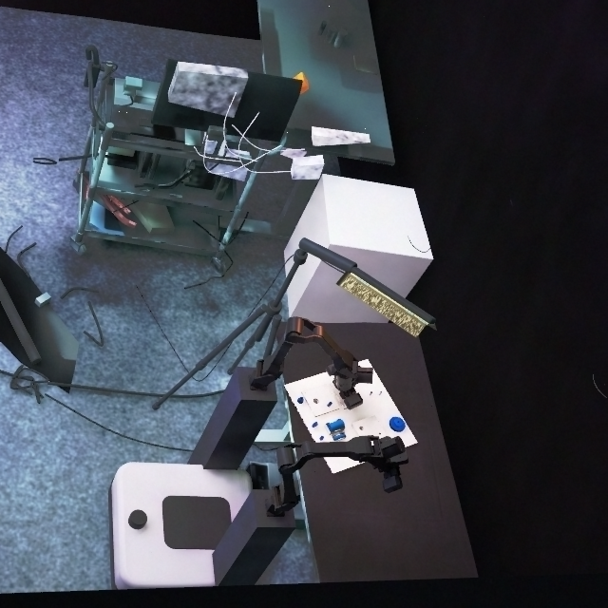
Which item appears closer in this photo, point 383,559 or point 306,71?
point 383,559

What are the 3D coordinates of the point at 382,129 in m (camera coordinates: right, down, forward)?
(0.356, -0.792, 5.439)

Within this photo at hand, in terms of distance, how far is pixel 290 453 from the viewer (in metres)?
3.795

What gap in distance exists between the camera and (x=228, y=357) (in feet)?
17.601

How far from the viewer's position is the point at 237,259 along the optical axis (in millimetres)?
5711

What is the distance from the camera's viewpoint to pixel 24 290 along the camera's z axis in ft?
17.129

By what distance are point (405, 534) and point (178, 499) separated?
0.935 m

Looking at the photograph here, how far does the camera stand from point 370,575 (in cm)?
407.3

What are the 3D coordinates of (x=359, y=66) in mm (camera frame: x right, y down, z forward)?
(261, -1116, 5617)

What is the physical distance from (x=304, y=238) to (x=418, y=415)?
0.872 m

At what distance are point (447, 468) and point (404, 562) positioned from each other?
0.448 m

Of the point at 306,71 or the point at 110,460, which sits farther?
the point at 306,71

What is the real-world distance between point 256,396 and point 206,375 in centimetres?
95.6

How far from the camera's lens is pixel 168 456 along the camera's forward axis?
4.977 meters

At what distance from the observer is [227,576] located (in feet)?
14.314

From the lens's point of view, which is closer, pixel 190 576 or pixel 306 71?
pixel 190 576

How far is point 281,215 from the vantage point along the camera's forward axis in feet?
18.974

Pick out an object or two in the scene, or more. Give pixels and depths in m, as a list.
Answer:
- cart (174, 186): 5.207 m
- light stand (350, 279): 4.027 m
